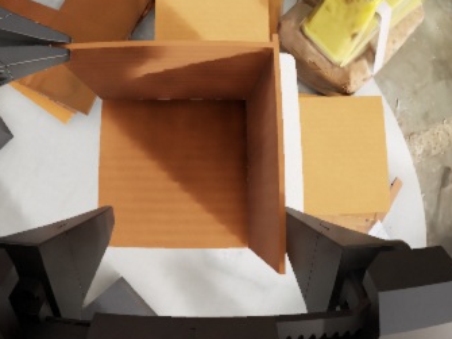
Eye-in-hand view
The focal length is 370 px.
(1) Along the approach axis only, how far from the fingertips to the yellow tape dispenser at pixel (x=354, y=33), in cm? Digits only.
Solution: 24.3
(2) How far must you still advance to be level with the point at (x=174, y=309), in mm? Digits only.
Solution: 191
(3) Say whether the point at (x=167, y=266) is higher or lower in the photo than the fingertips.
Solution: Lower
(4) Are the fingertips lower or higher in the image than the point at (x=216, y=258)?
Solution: Higher
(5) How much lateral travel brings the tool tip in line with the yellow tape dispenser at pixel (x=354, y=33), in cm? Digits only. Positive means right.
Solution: 17.1
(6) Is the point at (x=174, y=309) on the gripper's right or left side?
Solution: left
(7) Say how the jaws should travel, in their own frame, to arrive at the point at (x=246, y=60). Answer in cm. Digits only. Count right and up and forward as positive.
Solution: [2.8, 7.1, 4.7]
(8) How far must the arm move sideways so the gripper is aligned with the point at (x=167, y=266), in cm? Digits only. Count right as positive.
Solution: -4.9
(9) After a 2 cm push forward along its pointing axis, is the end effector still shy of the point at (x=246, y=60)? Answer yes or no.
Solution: Yes
